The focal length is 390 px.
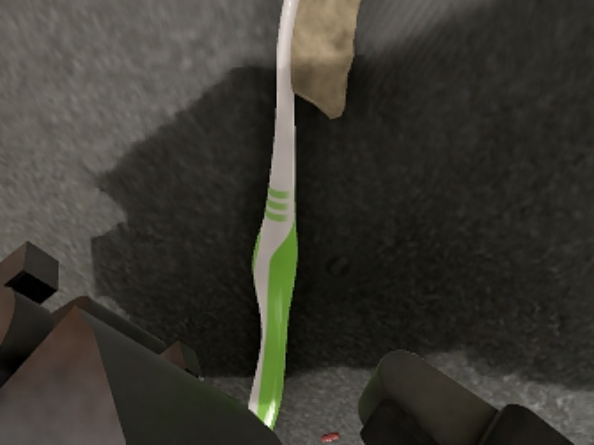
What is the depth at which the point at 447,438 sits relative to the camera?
0.083 m

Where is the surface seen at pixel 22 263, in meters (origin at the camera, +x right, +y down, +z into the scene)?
(-0.023, 0.003, 0.031)

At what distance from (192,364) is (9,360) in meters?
0.024

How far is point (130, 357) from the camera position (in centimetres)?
2.4

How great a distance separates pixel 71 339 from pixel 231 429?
0.043 ft

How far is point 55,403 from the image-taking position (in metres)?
0.020

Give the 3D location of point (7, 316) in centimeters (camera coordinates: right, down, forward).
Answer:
(-2.1, 0.7, 2.6)

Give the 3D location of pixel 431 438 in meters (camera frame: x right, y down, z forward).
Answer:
(0.026, 0.044, 0.083)

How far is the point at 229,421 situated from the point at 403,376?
70 millimetres

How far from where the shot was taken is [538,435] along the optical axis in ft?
0.266

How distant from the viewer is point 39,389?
0.021 metres

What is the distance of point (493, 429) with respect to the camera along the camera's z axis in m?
0.083

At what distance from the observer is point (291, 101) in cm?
9.2

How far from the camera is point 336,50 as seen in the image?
0.259 feet

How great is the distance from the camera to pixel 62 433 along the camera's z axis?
0.061 ft

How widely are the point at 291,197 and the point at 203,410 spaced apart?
0.266 ft
